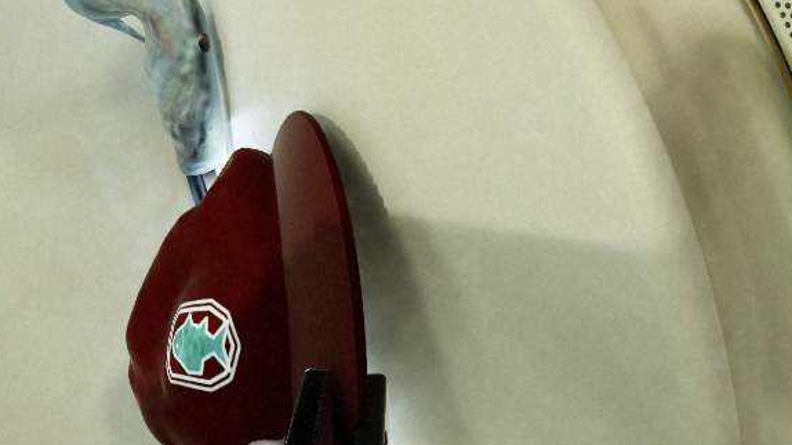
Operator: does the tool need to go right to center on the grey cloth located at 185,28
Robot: no
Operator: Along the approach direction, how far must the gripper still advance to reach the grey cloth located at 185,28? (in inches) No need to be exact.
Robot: 8 inches
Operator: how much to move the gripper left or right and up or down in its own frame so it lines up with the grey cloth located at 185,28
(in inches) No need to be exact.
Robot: 5 inches left; 5 inches up
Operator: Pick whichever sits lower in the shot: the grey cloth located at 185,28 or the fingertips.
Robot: the fingertips
